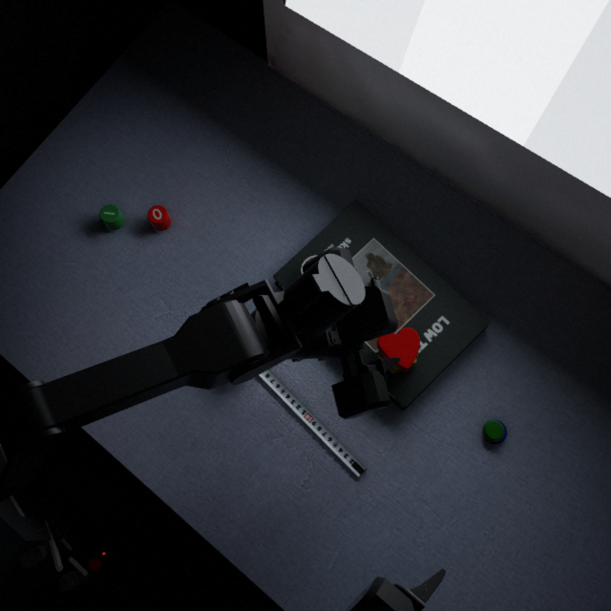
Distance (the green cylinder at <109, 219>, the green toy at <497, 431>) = 24 inches
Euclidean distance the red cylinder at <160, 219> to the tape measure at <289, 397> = 12 inches
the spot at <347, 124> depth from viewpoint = 42 inches
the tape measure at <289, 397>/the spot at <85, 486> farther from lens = the spot at <85, 486>
